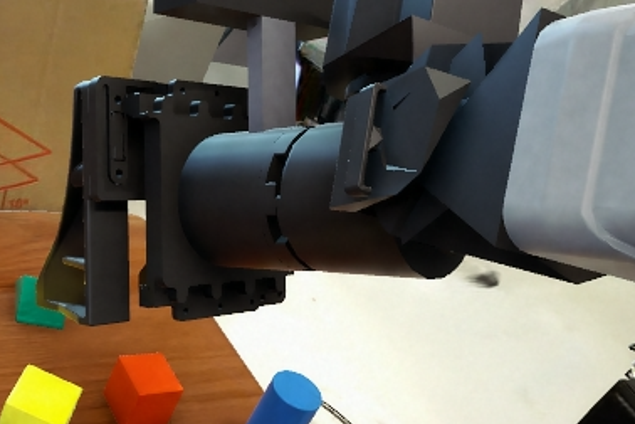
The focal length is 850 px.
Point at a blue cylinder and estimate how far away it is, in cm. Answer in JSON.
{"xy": [279, 402], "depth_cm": 44.8}
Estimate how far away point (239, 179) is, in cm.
32.2
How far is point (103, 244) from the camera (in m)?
0.349
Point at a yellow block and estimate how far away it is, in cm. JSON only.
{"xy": [37, 394], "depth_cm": 38.3}
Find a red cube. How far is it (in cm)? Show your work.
Location: (136, 377)
Opposite edges: (110, 407), (174, 374)
Size in pixels = sqrt((174 - 110)^2 + (407 - 374)^2) = 72 px
Actual size ≈ 4.0 cm
Depth = focal length * actual size / size in pixels = 850 * 4.0 / 72 = 47.2 cm
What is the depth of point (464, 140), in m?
0.212
